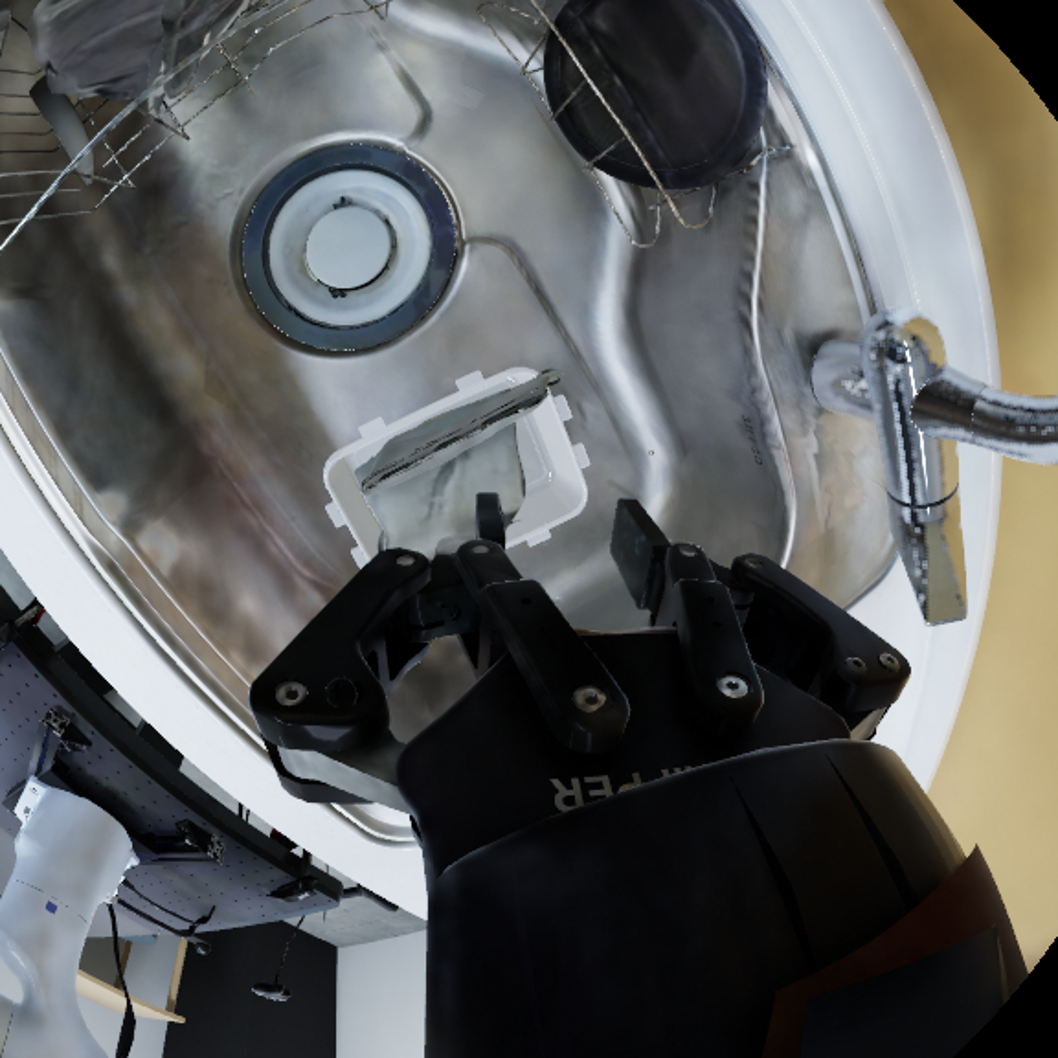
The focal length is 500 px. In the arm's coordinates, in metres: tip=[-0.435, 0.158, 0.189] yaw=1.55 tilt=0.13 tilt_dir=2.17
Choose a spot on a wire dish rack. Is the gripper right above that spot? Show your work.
Wire dish rack: pixel (78, 158)
Spot straight below the gripper: (485, 432)
Gap right in the image ≈ -0.233 m
Gap up in the image ≈ 0.181 m
Image right, in the arm's axes = (cos(yaw), sin(yaw)) = (cos(1.55), sin(1.55)) = (0.021, 1.000)
Image up, in the arm's axes = (-sin(yaw), cos(yaw)) = (-1.000, 0.021)
Move = gap right × image right + gap up × image up = -0.233 × (0.021, 1.000) + 0.181 × (-1.000, 0.021) = (-0.186, -0.229) m
Goal = tip + move = (-0.435, 0.158) + (-0.186, -0.229) = (-0.621, -0.071) m
Length of the move = √((-0.186)² + (-0.229)²) = 0.295 m
Lined up (within 0.02 m)? 0.295 ≥ 0.02, so no
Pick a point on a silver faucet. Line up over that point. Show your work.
Silver faucet: pixel (886, 366)
Spot straight below the gripper: (485, 432)
Gap right in the image ≈ 0.171 m
Gap up in the image ≈ 0.074 m
Image right, in the arm's axes = (cos(yaw), sin(yaw)) = (cos(1.55), sin(1.55)) = (0.021, 1.000)
Image up, in the arm's axes = (-sin(yaw), cos(yaw)) = (-1.000, 0.021)
Move = gap right × image right + gap up × image up = 0.171 × (0.021, 1.000) + 0.074 × (-1.000, 0.021) = (-0.070, 0.173) m
Goal = tip + move = (-0.435, 0.158) + (-0.070, 0.173) = (-0.505, 0.331) m
Length of the move = √((-0.070)² + 0.173²) = 0.187 m
Lined up before the move (within 0.02 m)? 0.187 ≥ 0.02, so no
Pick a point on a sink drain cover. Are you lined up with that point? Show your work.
Sink drain cover: pixel (326, 272)
Spot straight below the gripper: (485, 432)
Gap right in the image ≈ -0.121 m
Gap up in the image ≈ 0.120 m
Image right, in the arm's axes = (cos(yaw), sin(yaw)) = (cos(1.55), sin(1.55)) = (0.021, 1.000)
Image up, in the arm's axes = (-sin(yaw), cos(yaw)) = (-1.000, 0.021)
Move = gap right × image right + gap up × image up = -0.121 × (0.021, 1.000) + 0.120 × (-1.000, 0.021) = (-0.123, -0.118) m
Goal = tip + move = (-0.435, 0.158) + (-0.123, -0.118) = (-0.558, 0.040) m
Length of the move = √((-0.123)² + (-0.118)²) = 0.170 m
Lined up (within 0.02 m)? 0.170 ≥ 0.02, so no
